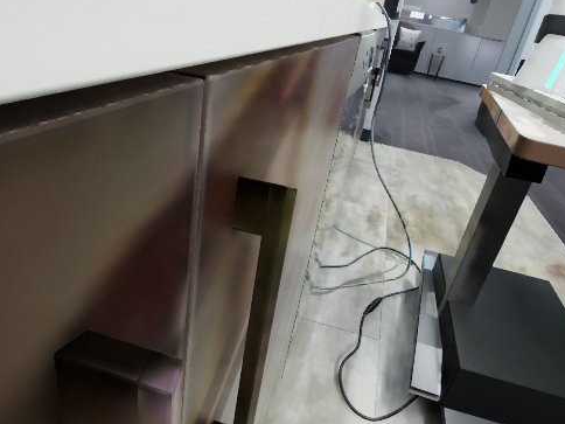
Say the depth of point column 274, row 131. 22.8 cm
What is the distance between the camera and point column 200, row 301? 18.0 cm
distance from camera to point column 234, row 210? 19.3 cm
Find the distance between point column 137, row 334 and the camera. 12.8 cm
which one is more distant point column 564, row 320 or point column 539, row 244 Point column 539, row 244
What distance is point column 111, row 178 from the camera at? 9.3 cm
